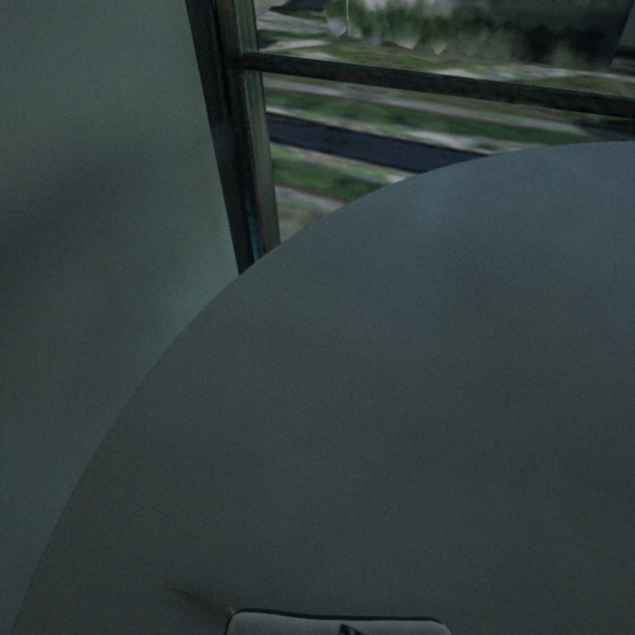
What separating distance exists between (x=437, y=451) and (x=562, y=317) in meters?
0.150

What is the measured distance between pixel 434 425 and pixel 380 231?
7.66 inches

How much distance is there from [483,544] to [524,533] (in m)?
0.024

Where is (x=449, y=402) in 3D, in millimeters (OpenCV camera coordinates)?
(85, 55, 339)

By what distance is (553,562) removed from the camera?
0.271 metres

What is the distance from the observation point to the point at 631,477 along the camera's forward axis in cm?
30.1

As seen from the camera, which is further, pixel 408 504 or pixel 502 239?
pixel 502 239

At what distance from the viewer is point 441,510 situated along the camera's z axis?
0.291 m

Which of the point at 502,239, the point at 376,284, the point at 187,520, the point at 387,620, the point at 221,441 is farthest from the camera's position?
the point at 502,239

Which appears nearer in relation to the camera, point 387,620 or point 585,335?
point 387,620

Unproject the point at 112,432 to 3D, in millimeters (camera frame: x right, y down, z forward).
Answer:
(-129, 72, 332)

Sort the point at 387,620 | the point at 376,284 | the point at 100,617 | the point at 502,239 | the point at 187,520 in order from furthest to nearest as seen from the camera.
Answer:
the point at 502,239 → the point at 376,284 → the point at 187,520 → the point at 100,617 → the point at 387,620

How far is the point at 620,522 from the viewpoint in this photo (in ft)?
0.932

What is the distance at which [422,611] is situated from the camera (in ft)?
0.847

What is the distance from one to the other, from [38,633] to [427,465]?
0.218 m

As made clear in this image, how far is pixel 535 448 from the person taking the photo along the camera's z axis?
315mm

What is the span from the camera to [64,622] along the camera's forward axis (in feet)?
0.853

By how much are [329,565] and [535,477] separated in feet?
0.418

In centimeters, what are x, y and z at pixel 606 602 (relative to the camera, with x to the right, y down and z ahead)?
(14.1, 13.9, 25.8)

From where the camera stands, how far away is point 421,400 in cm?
34.1

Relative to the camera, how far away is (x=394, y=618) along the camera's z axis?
18.6cm

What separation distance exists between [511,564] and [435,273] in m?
0.220

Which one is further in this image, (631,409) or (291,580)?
(631,409)
